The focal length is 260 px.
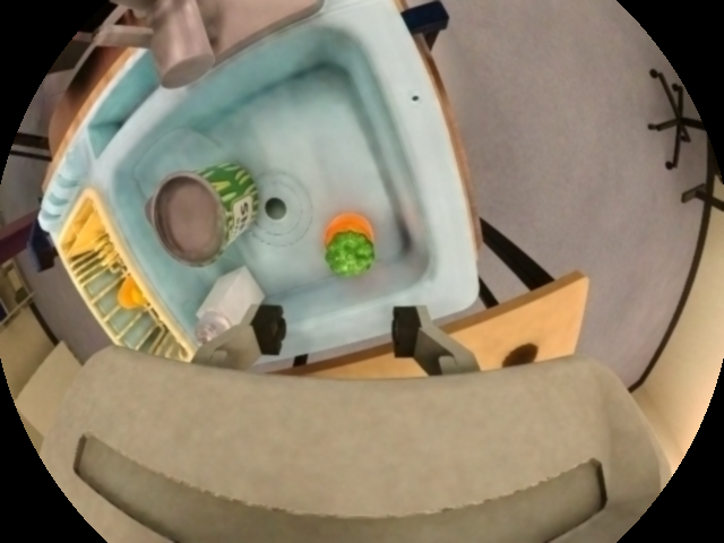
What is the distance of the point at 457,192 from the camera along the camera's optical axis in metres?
0.13

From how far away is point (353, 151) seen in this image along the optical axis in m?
0.17

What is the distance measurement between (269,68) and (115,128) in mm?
157

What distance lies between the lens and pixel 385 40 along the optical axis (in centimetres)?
9.0

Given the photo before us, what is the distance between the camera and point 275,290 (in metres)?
0.23

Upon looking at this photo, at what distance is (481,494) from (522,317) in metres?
0.34

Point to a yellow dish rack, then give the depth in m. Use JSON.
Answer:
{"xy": [72, 239], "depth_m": 0.148}

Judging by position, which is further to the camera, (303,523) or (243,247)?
(243,247)

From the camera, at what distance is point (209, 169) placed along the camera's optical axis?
0.461ft

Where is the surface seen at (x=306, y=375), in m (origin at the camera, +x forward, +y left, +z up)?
(0.359, 0.084, -0.156)

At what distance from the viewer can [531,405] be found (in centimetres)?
5.2

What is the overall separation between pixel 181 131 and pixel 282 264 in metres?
0.14

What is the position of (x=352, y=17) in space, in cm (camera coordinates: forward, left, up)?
(8.3, 0.5, 12.7)

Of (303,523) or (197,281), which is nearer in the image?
(303,523)

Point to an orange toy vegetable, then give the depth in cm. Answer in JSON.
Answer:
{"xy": [345, 253], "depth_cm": 15.9}

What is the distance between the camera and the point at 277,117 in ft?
0.51

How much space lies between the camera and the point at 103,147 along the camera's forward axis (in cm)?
11.3

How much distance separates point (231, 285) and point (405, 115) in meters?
0.17

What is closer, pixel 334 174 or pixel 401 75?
pixel 401 75
